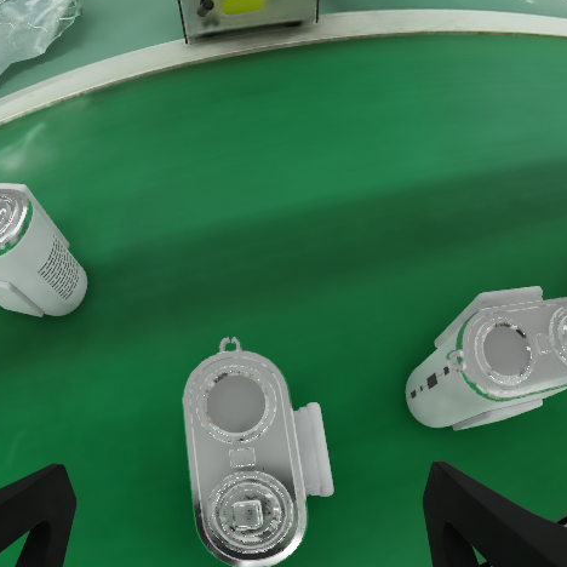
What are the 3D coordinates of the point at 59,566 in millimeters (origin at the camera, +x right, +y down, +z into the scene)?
(-54, 68, 79)

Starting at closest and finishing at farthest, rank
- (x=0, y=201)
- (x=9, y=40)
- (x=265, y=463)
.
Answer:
1. (x=265, y=463)
2. (x=0, y=201)
3. (x=9, y=40)

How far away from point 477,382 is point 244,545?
9.6cm

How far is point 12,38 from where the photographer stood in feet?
1.001

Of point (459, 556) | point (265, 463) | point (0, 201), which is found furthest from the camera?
point (0, 201)

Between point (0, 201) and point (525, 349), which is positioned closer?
point (525, 349)

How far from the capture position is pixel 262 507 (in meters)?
0.119

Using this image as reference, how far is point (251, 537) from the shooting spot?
0.115 m

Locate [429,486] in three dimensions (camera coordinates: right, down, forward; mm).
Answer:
(35, 48, 91)

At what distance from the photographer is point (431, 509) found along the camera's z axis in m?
0.087

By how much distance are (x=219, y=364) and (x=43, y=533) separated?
80 millimetres

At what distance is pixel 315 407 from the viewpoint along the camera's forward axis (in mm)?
147

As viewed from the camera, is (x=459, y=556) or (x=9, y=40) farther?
(x=9, y=40)

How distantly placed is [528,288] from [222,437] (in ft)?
0.456

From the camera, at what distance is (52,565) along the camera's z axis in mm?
76

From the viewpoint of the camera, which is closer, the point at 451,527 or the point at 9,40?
the point at 451,527

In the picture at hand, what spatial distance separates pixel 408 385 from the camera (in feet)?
0.692

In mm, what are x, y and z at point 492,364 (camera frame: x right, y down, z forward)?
(76, 29, 144)

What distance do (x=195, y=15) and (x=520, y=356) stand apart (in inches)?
13.69

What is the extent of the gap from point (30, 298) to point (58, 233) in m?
0.044

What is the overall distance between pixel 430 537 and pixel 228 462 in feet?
0.225

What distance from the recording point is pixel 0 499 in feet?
0.214

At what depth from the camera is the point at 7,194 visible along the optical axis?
0.585 ft
